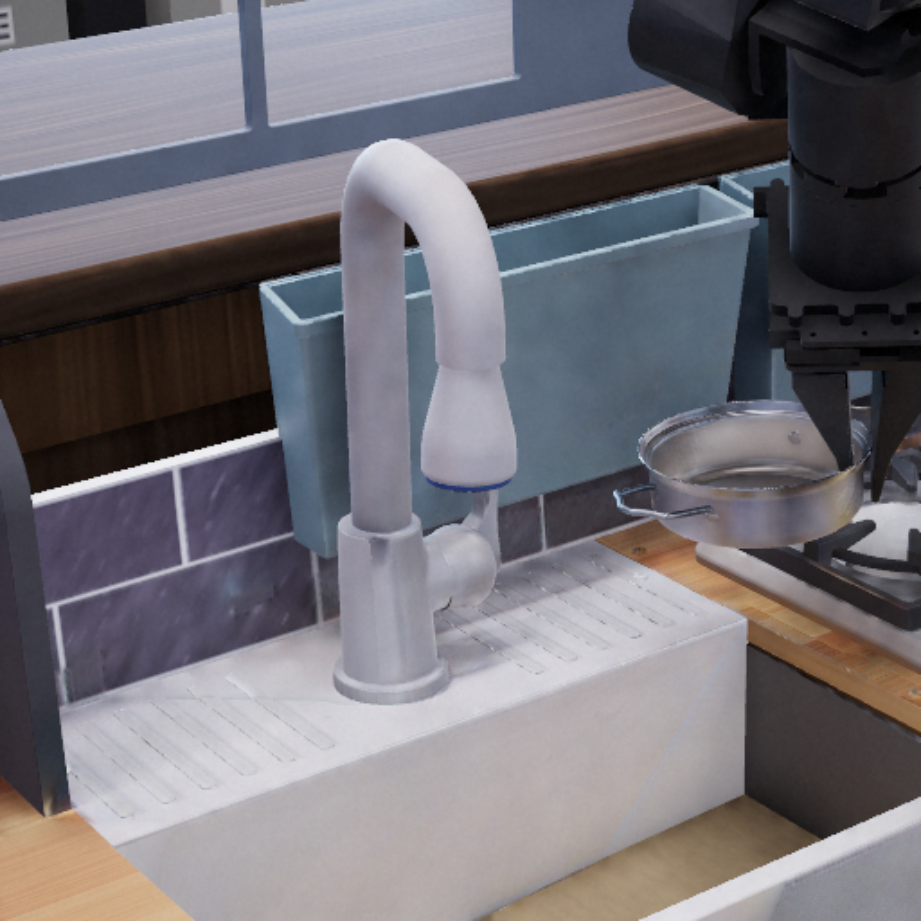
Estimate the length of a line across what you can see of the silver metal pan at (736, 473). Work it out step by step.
True span ≈ 8.8 cm
Opposite edges: (649, 473), (862, 473)
Span in the image = 862 − 649 = 213 px
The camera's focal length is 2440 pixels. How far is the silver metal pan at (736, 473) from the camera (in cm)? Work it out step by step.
Distance = focal length × true span ÷ span in the image = 2440 × 8.8 ÷ 213 = 100.8 cm
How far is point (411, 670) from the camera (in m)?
1.040
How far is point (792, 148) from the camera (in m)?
0.941
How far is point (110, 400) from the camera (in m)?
1.171
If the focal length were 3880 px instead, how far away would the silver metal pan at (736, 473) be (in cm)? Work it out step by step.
Distance = focal length × true span ÷ span in the image = 3880 × 8.8 ÷ 213 = 160.3 cm
